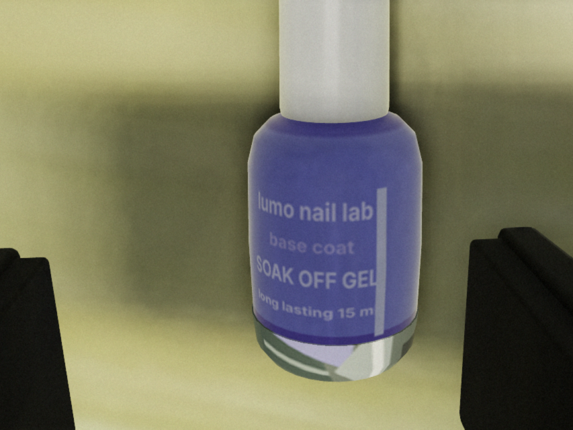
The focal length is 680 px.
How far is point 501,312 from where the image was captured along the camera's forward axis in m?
0.062

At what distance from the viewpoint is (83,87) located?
133 mm

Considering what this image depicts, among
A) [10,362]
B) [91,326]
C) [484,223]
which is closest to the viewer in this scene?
[10,362]

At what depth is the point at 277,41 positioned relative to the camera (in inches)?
4.81

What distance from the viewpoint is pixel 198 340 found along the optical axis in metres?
0.146

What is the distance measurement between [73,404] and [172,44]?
3.44 inches

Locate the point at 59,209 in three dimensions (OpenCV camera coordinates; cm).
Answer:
(-4.8, -0.1, 14.3)

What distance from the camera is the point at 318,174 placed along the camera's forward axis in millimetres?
99

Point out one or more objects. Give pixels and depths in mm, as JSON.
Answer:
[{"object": "purple nail polish bottle", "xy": [303, 241], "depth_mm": 102}]

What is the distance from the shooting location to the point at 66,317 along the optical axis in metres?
0.151

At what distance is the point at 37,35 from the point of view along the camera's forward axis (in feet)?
0.430

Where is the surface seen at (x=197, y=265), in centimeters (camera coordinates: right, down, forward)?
(-1.8, 1.0, 14.0)

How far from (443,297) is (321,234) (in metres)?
0.041

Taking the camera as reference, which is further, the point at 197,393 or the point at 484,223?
the point at 197,393

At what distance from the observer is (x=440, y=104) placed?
0.120 m

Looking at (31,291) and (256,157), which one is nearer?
(31,291)

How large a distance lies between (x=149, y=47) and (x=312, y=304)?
0.191ft

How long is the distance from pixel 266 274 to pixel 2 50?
0.071 metres
